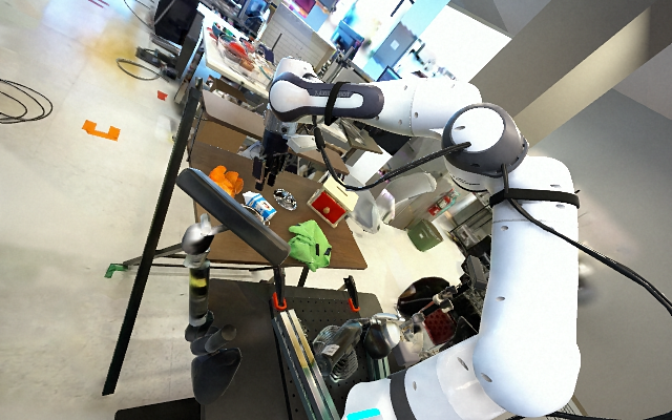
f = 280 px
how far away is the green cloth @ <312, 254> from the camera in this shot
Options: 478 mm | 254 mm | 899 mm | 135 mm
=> 899 mm
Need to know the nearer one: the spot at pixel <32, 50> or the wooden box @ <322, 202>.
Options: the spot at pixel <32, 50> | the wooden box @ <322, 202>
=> the wooden box @ <322, 202>
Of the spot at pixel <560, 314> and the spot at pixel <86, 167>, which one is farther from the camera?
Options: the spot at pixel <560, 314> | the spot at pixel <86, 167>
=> the spot at pixel <86, 167>
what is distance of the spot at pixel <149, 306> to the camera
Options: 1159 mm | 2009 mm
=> 1159 mm
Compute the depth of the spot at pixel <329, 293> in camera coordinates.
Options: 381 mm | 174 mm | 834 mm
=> 834 mm
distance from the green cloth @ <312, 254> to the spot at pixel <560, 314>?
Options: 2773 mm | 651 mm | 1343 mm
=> 651 mm
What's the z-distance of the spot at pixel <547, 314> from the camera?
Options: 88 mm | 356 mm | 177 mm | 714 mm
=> 356 mm
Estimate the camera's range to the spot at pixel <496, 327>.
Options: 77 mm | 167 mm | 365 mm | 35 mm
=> 365 mm
